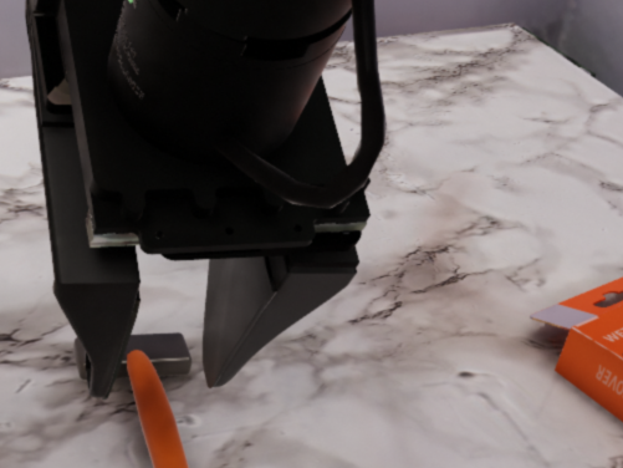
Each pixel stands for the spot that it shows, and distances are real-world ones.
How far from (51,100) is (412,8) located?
477mm

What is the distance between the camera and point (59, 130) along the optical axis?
389 millimetres

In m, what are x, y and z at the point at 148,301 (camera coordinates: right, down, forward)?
(-0.065, 0.027, 0.536)

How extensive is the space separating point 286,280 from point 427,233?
0.240m

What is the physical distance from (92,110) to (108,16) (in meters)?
0.034

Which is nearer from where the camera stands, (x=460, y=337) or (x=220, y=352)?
(x=220, y=352)

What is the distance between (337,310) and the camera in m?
0.556

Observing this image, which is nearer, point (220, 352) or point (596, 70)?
point (220, 352)

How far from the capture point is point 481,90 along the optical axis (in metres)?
0.766

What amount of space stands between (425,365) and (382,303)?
4.2cm

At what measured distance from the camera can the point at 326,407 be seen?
0.501 metres

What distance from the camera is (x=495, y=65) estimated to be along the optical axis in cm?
79.9

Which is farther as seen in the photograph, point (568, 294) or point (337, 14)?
point (568, 294)

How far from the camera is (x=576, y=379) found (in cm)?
53.8

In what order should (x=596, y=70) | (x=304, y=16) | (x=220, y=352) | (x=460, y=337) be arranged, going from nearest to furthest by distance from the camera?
(x=304, y=16) → (x=220, y=352) → (x=460, y=337) → (x=596, y=70)

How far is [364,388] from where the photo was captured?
0.515 m

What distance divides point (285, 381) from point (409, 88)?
28.4 centimetres

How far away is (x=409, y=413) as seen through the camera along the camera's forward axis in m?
0.507

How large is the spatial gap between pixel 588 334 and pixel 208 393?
0.153 metres

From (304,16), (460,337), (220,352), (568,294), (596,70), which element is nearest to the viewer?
(304,16)

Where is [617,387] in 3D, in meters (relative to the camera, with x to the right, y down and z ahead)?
(0.119, 0.060, 0.523)

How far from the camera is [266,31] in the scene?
32.1cm

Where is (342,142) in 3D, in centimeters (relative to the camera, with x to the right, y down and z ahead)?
(1.6, -4.6, 68.2)
